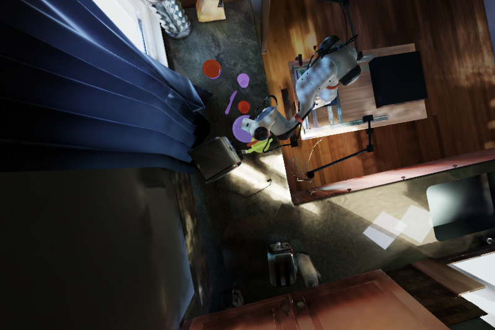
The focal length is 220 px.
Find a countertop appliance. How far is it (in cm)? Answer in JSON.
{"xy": [216, 155], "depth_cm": 115.6}
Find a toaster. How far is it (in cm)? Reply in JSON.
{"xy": [281, 258], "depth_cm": 135.9}
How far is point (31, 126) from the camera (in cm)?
42.8
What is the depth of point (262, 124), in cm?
102.2
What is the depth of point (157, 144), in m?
0.944
